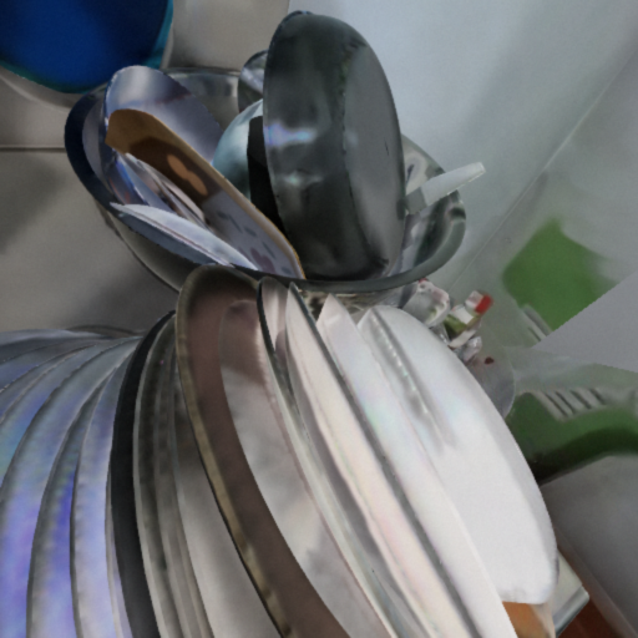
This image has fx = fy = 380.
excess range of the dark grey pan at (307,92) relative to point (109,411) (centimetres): 12.6
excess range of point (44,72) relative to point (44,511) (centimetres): 24.9
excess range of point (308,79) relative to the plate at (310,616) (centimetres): 15.9
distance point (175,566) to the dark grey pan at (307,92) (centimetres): 26.2
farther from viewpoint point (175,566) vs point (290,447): point (290,447)
